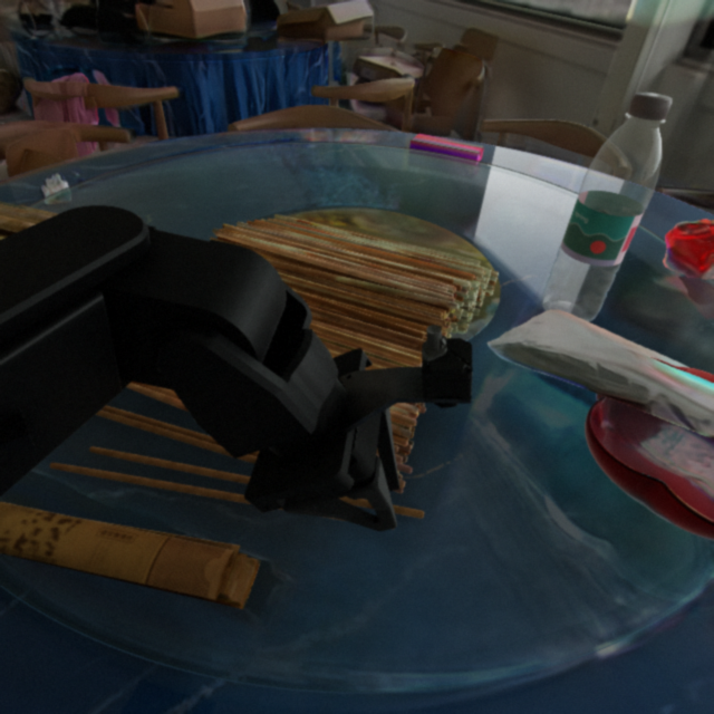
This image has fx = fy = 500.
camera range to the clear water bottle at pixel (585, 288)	54.3 centimetres
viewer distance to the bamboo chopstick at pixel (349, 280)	48.8 centimetres
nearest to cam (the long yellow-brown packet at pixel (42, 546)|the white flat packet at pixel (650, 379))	The long yellow-brown packet
